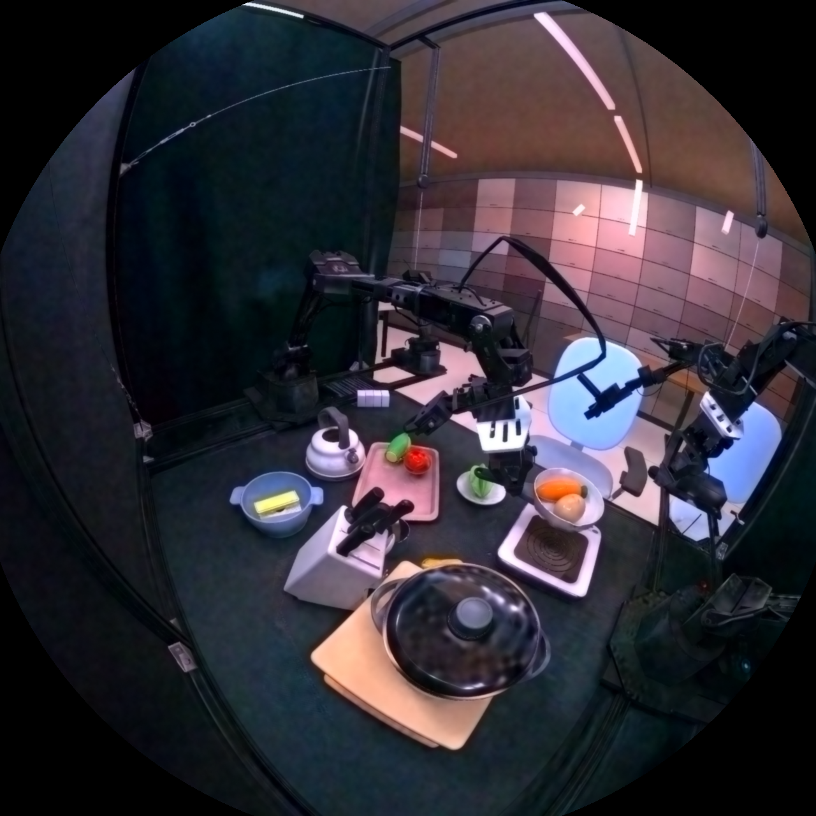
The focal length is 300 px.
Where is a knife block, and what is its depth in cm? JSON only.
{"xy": [340, 575], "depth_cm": 28.2}
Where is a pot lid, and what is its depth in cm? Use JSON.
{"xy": [477, 651], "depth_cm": 15.2}
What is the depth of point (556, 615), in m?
0.320
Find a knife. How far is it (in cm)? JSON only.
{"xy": [356, 538], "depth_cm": 25.4}
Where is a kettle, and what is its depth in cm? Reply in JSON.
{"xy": [328, 452], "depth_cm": 54.0}
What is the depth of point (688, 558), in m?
0.366
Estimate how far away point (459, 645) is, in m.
0.156
